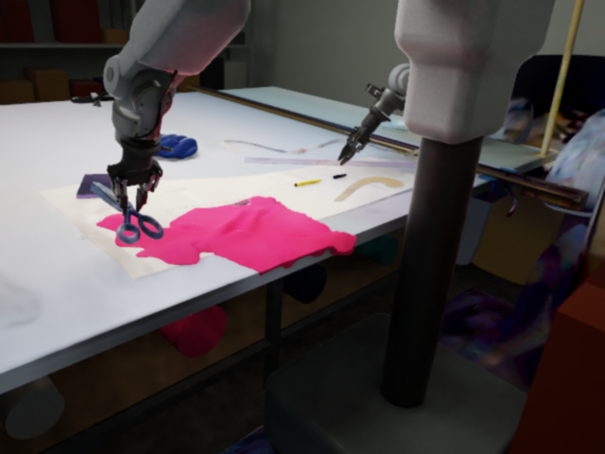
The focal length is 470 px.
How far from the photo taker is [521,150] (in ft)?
6.234

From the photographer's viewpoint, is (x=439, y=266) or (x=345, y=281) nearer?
(x=439, y=266)

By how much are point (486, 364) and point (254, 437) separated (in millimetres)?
953

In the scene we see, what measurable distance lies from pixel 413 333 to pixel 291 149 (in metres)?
0.816

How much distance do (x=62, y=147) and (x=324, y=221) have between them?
97.3 centimetres

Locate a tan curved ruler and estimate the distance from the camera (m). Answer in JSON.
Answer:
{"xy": [349, 192], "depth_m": 1.319}

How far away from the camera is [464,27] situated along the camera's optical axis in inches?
31.40

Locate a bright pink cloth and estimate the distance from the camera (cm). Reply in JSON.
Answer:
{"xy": [235, 226], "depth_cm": 105.4}

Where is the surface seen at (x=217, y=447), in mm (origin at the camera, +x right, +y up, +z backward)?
(-271, -707, -1509)

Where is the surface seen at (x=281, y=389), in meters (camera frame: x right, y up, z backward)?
(-0.059, -0.450, -1.308)

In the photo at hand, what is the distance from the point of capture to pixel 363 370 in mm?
1398

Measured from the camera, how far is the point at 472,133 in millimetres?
932

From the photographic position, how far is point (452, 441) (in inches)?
46.56

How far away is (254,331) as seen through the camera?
1694mm

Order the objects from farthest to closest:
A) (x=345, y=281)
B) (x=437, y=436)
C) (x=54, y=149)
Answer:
(x=345, y=281)
(x=54, y=149)
(x=437, y=436)

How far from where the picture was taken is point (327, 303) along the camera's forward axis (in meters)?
1.889

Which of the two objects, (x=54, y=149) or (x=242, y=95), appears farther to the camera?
(x=242, y=95)

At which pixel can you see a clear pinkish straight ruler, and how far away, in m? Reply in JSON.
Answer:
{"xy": [299, 163], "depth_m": 1.470}

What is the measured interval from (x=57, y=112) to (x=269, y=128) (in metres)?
0.909

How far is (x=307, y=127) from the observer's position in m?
2.044

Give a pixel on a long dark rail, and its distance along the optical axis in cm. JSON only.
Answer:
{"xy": [566, 199], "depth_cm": 137.9}
